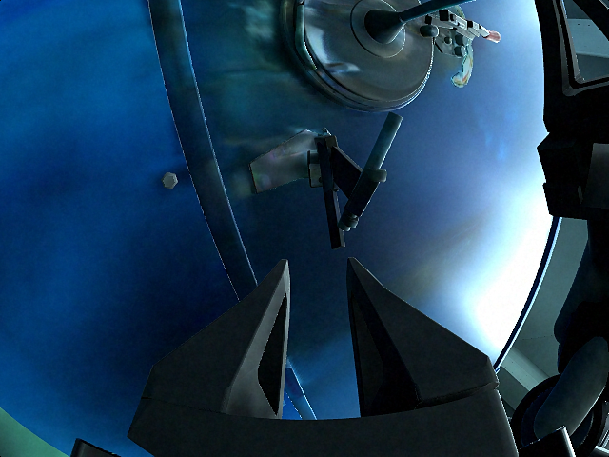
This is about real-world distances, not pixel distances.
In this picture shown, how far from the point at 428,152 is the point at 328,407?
0.411 metres

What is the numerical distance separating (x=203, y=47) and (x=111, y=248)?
0.151m

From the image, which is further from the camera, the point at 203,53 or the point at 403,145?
the point at 403,145

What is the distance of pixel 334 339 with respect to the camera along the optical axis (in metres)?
0.293

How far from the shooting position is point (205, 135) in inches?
5.79

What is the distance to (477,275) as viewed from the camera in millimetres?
375

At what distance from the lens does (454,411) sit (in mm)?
32

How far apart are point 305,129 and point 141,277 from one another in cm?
16.3

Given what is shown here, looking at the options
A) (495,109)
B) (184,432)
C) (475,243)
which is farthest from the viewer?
(475,243)

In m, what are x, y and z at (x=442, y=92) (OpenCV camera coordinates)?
(0.141, -0.139, 0.217)

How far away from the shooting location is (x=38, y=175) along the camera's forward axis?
0.106m

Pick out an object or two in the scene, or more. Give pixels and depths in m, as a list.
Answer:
- dark clamp (325,157): 0.157 m
- grey plate (284,168): 0.191 m

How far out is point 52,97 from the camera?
0.308 feet

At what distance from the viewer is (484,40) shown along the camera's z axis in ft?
0.685

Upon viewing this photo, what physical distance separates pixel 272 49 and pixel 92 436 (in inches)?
20.15

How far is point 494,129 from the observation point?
0.869ft

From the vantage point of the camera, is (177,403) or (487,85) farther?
(487,85)

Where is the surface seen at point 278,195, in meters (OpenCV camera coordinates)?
(-0.020, -0.025, 0.201)
